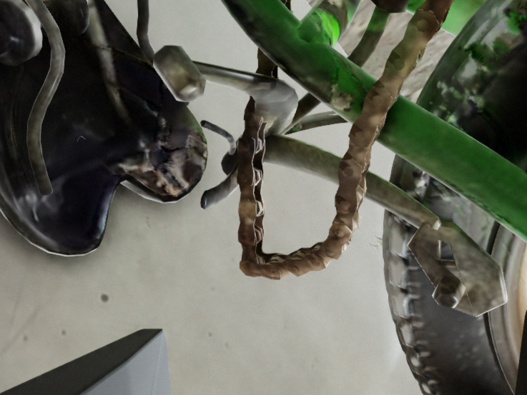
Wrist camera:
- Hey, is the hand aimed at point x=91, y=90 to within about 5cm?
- no
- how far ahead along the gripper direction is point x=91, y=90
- around 29.0cm
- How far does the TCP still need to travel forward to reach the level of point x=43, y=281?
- around 21.1cm
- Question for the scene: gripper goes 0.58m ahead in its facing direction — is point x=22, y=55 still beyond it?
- no
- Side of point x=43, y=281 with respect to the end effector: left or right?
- left
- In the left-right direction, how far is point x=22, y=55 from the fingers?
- left: 13.0cm
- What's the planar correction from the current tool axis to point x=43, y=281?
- left: 12.5cm; down: 10.0cm
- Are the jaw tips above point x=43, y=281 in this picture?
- no
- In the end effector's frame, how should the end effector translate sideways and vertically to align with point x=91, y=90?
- left: 11.8cm; down: 3.2cm
